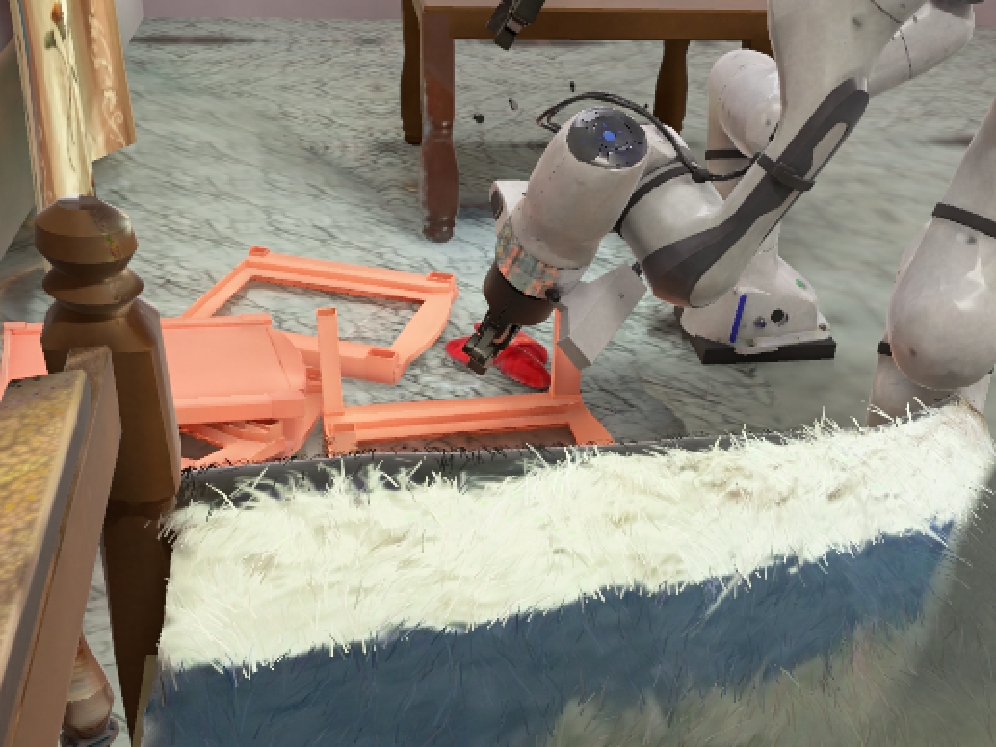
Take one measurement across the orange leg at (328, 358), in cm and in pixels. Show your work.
Physical size: about 13.3 cm
Edge pixels: (325, 308), (333, 411)
Apparent size = sqrt((333 - 325)^2 + (411 - 308)^2) = 103 px
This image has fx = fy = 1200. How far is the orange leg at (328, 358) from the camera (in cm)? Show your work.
Depth = focal length * physical size / apparent size = 1200 * 13.3 / 103 = 155.0 cm
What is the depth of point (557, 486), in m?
0.712
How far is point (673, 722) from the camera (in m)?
0.571
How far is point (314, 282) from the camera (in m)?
1.849
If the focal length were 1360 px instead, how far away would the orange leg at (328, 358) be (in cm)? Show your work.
Depth = focal length * physical size / apparent size = 1360 * 13.3 / 103 = 175.6 cm
